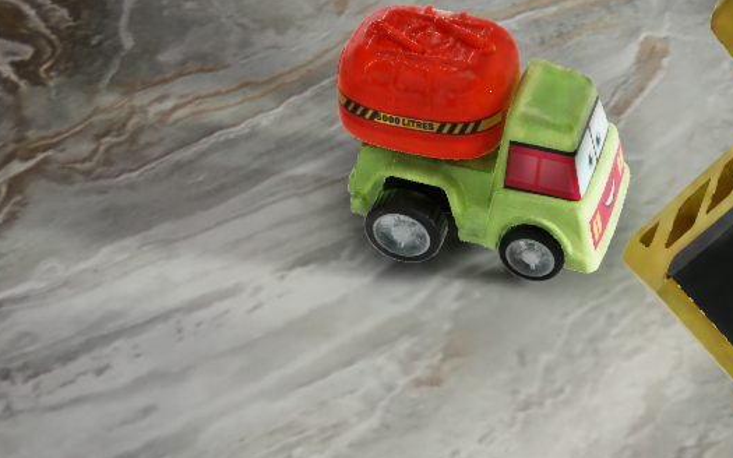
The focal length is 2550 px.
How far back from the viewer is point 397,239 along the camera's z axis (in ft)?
1.435

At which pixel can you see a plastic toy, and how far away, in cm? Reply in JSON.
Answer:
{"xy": [444, 115], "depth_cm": 42.1}

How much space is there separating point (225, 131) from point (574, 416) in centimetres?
9.3

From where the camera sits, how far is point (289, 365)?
426 millimetres

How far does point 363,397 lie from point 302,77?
8.1 cm

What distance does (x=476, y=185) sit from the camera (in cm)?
43.0

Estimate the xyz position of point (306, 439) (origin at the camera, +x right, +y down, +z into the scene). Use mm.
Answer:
(-10, 34, 415)

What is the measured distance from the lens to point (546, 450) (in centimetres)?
41.0

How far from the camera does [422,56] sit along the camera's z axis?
0.423 m

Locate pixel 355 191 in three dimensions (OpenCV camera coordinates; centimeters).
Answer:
(-0.2, -0.6, 43.9)

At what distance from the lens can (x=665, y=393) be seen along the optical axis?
1.370 feet

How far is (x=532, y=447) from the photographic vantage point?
411 millimetres

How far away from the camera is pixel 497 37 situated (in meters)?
0.429
